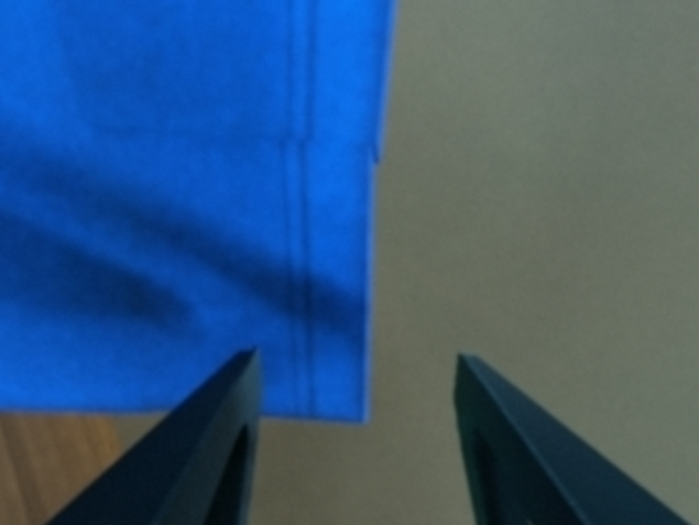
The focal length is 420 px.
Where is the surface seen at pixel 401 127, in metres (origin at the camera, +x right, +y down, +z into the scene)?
(0.040, -0.112, 0.316)

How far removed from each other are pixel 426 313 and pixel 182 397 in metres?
0.241

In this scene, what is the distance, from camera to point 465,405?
3.63 inches

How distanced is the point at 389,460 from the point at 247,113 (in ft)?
1.153

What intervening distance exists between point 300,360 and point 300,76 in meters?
0.072

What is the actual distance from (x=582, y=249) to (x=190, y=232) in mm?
275

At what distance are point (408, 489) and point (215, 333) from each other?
31.5cm

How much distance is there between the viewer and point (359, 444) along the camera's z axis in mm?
387

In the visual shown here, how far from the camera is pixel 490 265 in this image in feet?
1.037

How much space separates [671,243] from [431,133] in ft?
0.548

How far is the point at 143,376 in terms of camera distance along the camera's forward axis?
12.1cm

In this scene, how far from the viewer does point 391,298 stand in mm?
350

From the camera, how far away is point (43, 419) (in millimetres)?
444

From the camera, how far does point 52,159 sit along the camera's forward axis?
0.286 ft

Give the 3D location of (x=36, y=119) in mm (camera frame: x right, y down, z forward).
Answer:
(-68, -32, 82)

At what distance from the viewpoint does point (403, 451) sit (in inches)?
14.68

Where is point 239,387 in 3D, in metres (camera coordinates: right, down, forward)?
(-0.019, 0.019, 0.078)

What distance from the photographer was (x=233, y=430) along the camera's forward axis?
0.075 metres
